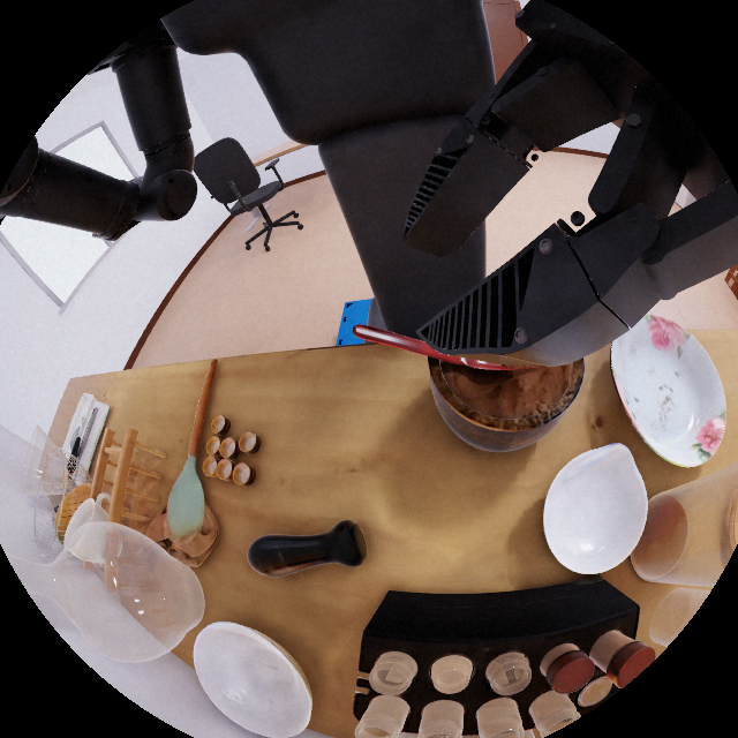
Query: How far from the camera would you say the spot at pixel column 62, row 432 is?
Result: Roughly 595mm from the viewpoint.
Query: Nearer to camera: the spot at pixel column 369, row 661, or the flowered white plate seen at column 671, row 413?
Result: The spot at pixel column 369, row 661 is closer.
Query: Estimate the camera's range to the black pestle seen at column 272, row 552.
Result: It's about 218mm away.
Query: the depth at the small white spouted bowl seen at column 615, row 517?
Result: That's 171mm.
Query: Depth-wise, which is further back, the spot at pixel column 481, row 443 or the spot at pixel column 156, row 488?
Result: Farther: the spot at pixel column 156, row 488
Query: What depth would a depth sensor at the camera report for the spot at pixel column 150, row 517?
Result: That's 321mm.
